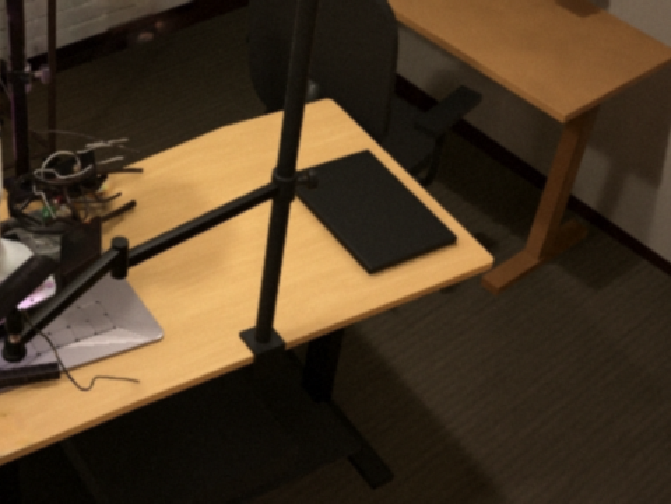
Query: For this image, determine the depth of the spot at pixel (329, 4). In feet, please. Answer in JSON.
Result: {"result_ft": 10.1}
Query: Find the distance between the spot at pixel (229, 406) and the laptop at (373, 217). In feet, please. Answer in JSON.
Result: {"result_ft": 2.3}
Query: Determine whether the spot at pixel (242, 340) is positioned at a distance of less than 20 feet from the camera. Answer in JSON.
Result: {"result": true}
